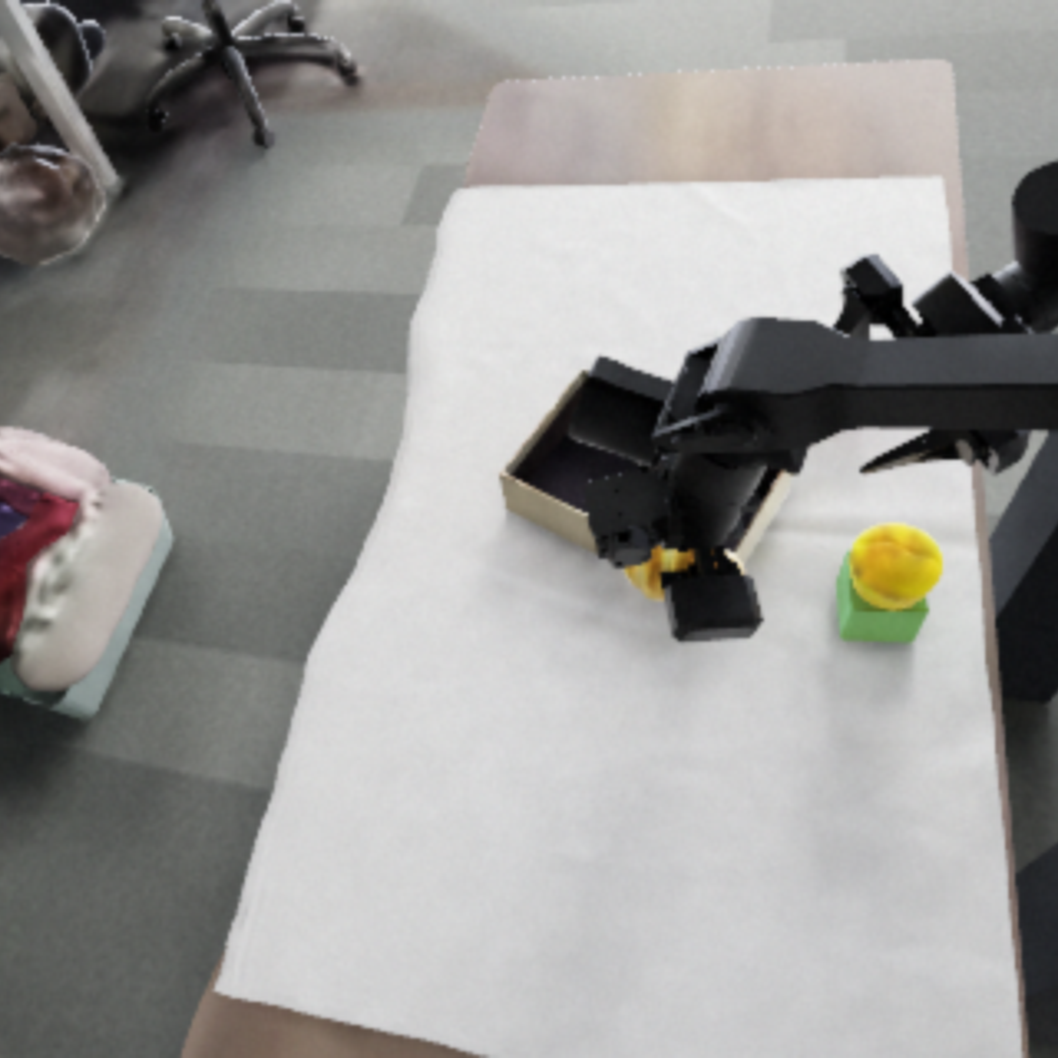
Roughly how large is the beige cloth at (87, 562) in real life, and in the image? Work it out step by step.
Physical span ≈ 43.6 cm
Endpoints: (30, 690), (123, 483)
Apparent span = √((123 − 30)² + (690 − 483)²) = 227 px
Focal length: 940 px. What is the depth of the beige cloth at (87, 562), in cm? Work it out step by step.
Depth = focal length × physical span / apparent span = 940 × 43.6 / 227 = 180.5 cm
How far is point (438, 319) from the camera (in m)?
1.166
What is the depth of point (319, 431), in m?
2.129
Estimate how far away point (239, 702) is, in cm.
179.5
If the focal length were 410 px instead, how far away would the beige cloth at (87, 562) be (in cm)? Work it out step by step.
Depth = focal length × physical span / apparent span = 410 × 43.6 / 227 = 78.7 cm
